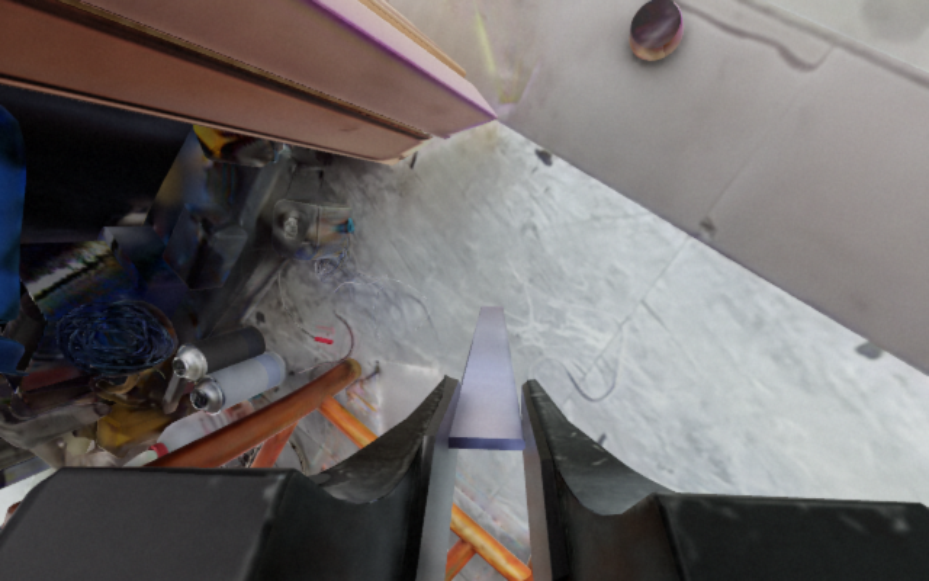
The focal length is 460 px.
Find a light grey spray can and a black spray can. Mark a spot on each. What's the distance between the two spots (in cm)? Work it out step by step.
Light grey spray can: at (269, 365), depth ≈ 76.9 cm
Black spray can: at (228, 353), depth ≈ 73.3 cm
Gap across the image ≈ 5.5 cm
Depth gap = 76.9 - 73.3 = 3.6 cm
Distance = √(gap across the image² + depth gap²) = √(5.5² + 3.6²) = 6.6 cm
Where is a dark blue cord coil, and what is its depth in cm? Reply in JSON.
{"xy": [92, 318], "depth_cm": 61.9}
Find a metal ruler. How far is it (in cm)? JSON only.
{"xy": [479, 420], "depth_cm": 12.7}
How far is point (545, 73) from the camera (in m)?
0.56
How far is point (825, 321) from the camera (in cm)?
48.5
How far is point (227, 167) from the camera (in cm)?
70.0
